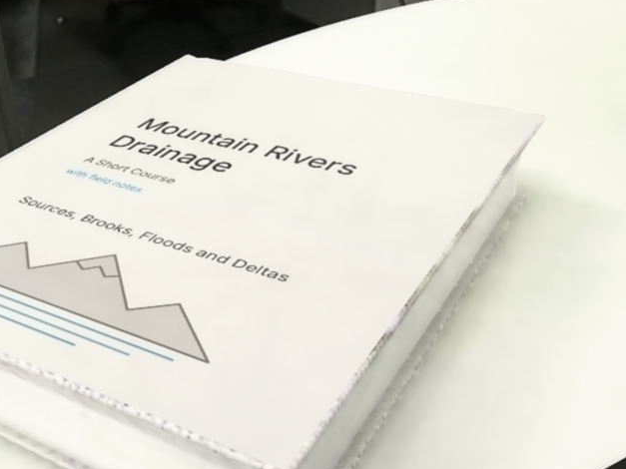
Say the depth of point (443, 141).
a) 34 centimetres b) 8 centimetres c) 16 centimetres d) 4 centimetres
a
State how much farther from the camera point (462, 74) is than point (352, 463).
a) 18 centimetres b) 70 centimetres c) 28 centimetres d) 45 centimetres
c
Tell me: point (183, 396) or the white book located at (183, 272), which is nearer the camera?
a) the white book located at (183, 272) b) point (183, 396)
b
